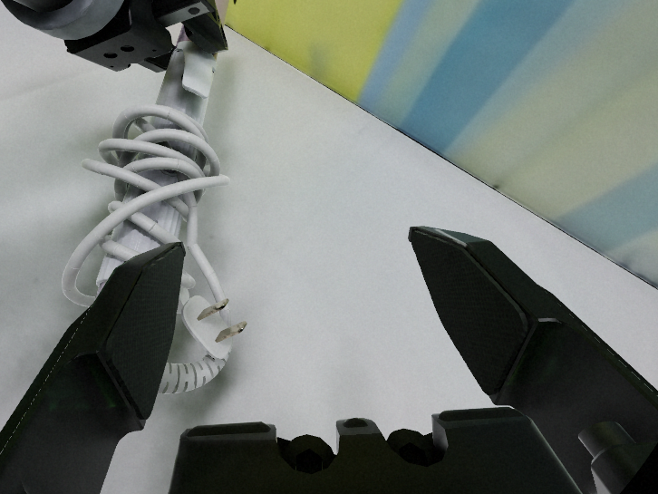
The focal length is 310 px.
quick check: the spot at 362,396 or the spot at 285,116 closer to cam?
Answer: The spot at 362,396.
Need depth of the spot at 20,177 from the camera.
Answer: 20.2 cm.
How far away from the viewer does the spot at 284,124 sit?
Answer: 32.3 cm.
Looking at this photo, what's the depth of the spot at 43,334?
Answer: 16.7 cm.
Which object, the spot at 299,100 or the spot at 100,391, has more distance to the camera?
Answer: The spot at 299,100.
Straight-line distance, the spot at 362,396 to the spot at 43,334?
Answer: 20.2 cm.
